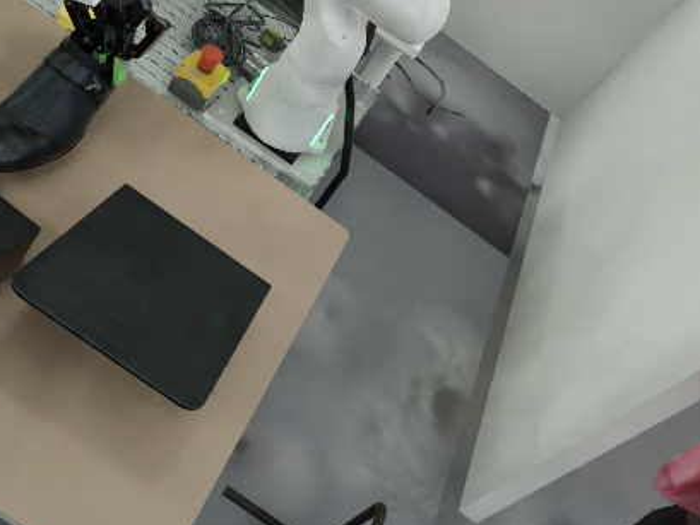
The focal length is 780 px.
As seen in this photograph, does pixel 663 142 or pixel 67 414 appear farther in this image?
pixel 663 142

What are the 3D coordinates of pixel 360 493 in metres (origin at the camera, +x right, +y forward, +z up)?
(0.023, 1.998, -0.581)

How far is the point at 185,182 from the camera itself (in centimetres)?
105.4

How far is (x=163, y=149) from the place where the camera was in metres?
1.068

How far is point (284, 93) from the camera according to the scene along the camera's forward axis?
128.7 cm

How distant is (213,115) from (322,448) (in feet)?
3.316

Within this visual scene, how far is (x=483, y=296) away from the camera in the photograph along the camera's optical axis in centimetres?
270.2

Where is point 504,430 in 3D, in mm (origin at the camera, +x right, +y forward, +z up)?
(423, 2184, -460)

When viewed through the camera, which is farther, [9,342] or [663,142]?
[663,142]

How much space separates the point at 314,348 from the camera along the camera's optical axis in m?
2.187

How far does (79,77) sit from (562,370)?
5.140ft

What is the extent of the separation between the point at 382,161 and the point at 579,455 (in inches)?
53.90

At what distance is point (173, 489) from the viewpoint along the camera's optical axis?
80.5cm

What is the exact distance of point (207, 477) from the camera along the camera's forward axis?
832 millimetres

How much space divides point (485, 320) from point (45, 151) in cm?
194.3

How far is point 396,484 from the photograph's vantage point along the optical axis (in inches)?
81.48
